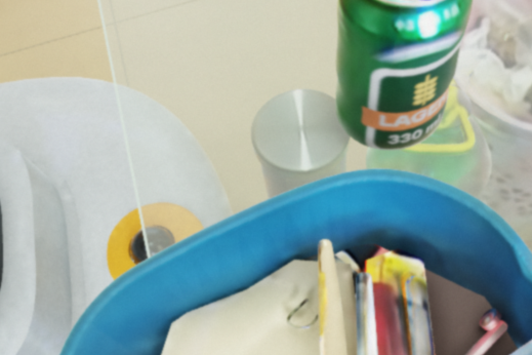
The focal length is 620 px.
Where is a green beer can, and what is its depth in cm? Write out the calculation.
Pixel: (420, 47)
Edges: (336, 51), (459, 56)
Apparent span = √((459 - 336)² + (56 - 51)²) = 123 px
Real span ≈ 6.4 cm
Depth = focal length × real span / apparent span = 620 × 6.4 / 123 = 32.3 cm
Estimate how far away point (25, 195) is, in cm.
52.2
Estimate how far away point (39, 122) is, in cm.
64.8
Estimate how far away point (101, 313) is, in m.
0.269
